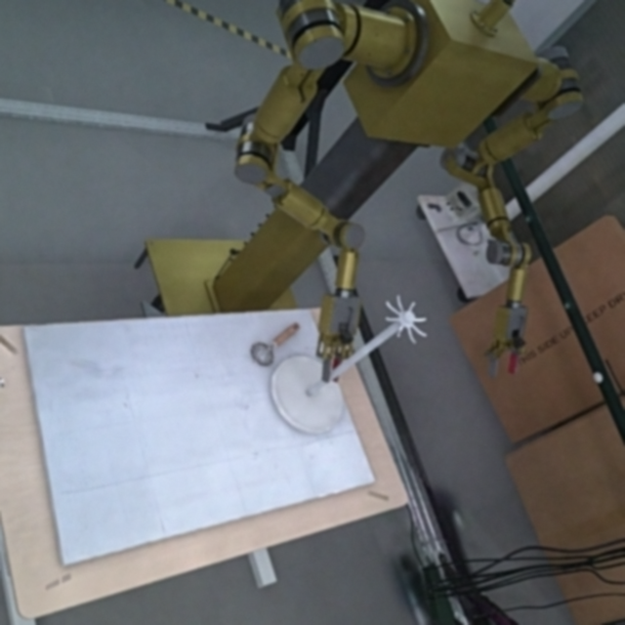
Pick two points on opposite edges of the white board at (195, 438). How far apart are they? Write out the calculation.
Physical span: about 50.7 cm
Endpoints: (163, 318), (218, 524)
Span in pixels = sqrt((218 - 163)^2 + (524 - 318)^2) = 213 px
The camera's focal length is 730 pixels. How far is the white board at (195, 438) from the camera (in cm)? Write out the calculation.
Depth = focal length * physical span / span in pixels = 730 * 50.7 / 213 = 173.8 cm
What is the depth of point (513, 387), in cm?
315.8
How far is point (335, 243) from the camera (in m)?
1.768
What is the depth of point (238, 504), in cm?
163.4
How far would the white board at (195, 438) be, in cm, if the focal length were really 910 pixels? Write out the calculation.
Depth = focal length * physical span / span in pixels = 910 * 50.7 / 213 = 216.6 cm
